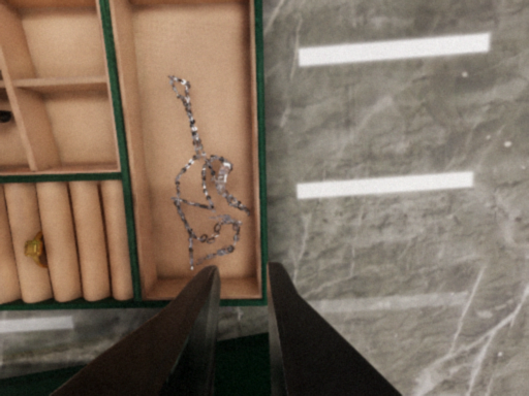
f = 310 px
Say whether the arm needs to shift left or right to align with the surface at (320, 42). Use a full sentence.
In the photo, the surface at (320, 42) is found to the right of the gripper.
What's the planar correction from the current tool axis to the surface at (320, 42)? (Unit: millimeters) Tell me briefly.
Go 35 millimetres to the right and 108 millimetres up.
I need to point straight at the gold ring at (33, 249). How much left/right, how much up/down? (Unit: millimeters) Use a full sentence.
The sideways and vertical offset from the gripper's axis to the gold ring at (33, 249) is 105 millimetres to the left and 8 millimetres up.
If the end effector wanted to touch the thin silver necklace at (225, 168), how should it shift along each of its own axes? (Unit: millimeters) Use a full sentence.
Your fingertips get to the thin silver necklace at (225, 168) if you move the hand 12 millimetres to the left, 46 millimetres up and 44 millimetres forward.
